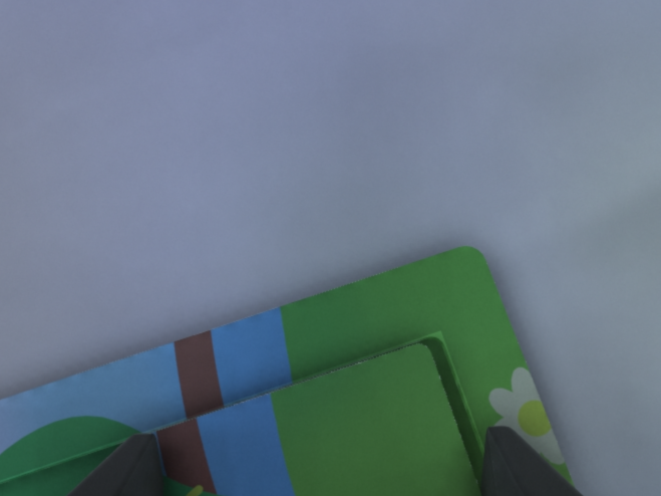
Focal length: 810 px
From the lens, pixel [114, 430] is about 12.1 centimeters away.
Pixel [98, 212] sits 13.4 centimeters from the camera.
The 3D distance between pixel [98, 212] and pixel [626, 133] comes to 8.9 centimeters.
From the lens, pixel [542, 45] is about 14.0 centimeters away.
